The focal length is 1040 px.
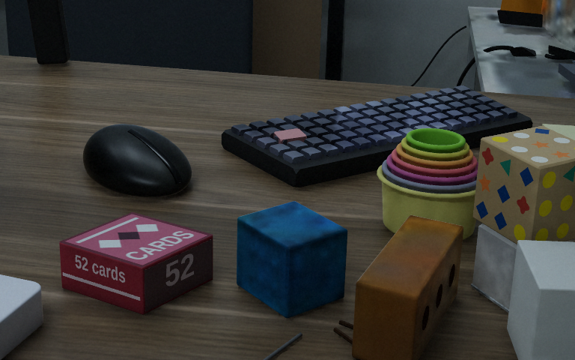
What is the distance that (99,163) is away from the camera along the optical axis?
0.857 m

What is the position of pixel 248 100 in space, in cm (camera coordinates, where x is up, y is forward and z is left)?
(8.3, 108.7, 4.1)

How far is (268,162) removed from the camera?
2.937 feet

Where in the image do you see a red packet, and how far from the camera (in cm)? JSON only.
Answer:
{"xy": [141, 264], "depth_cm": 66.0}

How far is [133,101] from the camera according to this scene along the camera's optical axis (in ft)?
3.516

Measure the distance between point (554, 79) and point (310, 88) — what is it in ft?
2.194

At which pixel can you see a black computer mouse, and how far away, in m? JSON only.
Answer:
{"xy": [138, 155], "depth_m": 0.852}

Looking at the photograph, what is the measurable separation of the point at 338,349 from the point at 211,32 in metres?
1.148

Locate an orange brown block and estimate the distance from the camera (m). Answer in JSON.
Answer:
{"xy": [396, 309], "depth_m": 0.603}

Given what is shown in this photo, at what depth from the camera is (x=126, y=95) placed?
1.090 m

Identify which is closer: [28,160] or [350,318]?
[350,318]

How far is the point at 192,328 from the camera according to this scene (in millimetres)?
658

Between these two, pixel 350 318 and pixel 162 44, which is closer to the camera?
pixel 350 318

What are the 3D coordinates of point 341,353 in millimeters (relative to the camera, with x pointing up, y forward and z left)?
(-105, 635, -33)

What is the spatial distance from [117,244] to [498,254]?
0.250 meters

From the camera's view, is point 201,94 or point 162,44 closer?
point 201,94

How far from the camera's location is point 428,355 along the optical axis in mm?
635

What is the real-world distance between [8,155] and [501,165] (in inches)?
18.03

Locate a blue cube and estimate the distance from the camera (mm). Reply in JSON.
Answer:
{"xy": [297, 247], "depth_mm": 654}

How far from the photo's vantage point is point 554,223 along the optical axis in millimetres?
667

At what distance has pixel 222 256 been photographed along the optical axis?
0.751m
